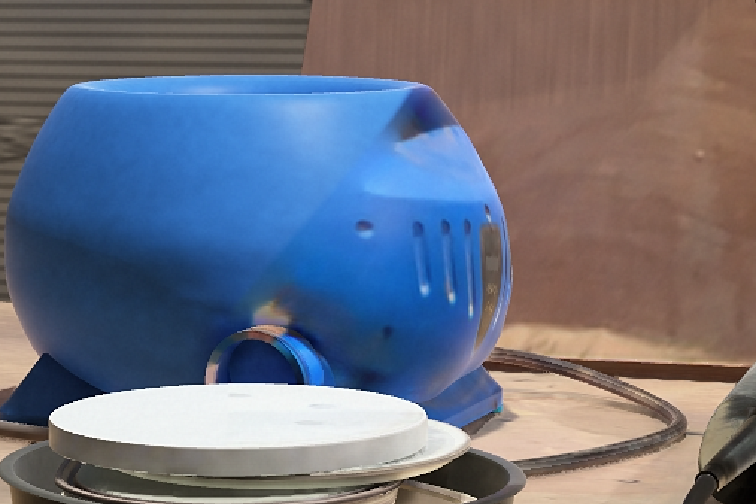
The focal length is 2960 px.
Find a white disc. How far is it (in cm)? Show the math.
Position in the image: (246, 446)
Endpoints: (49, 430), (427, 430)
Apparent span = 427 - 49 = 378 px
Physical span ≈ 14.3 cm
Distance = focal length * physical span / apparent span = 2960 * 14.3 / 378 = 112.0 cm
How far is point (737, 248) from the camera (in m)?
1.560
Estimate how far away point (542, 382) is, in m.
1.572
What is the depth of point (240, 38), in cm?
182.8
